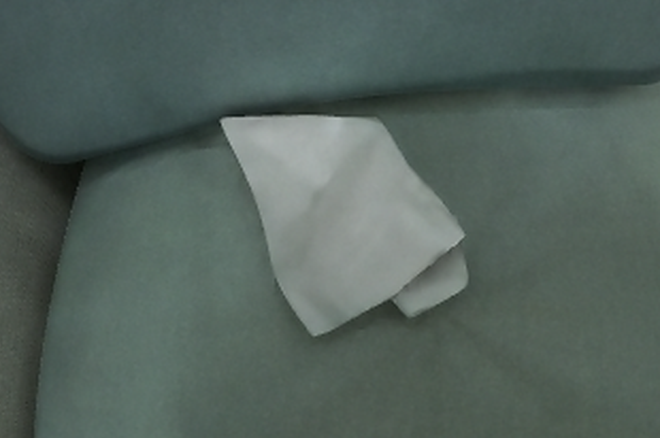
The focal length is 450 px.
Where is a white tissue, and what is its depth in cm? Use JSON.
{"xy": [320, 228], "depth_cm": 26.6}
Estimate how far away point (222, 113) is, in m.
0.317
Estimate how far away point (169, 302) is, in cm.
30.2
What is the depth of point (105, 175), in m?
0.374
